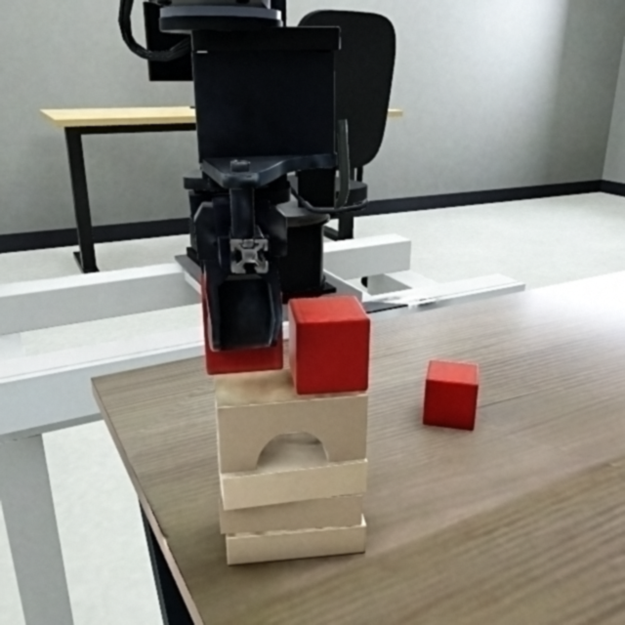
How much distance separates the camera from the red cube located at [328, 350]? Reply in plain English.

The depth at the red cube located at [328, 350] is 24.9 cm.

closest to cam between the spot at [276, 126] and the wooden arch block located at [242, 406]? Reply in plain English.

Of the spot at [276, 126] and the wooden arch block located at [242, 406], the camera is closer to the spot at [276, 126].

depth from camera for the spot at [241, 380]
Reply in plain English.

The range from the camera to the spot at [241, 380] is 26.8 cm.

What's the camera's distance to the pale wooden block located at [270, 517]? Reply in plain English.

The pale wooden block located at [270, 517] is at a depth of 26.8 cm.

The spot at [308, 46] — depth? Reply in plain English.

Looking through the camera, the spot at [308, 46] is about 20.4 cm away.

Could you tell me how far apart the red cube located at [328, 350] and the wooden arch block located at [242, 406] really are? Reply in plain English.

A string stretched from the red cube located at [328, 350] to the wooden arch block located at [242, 406] would measure 3.9 cm.

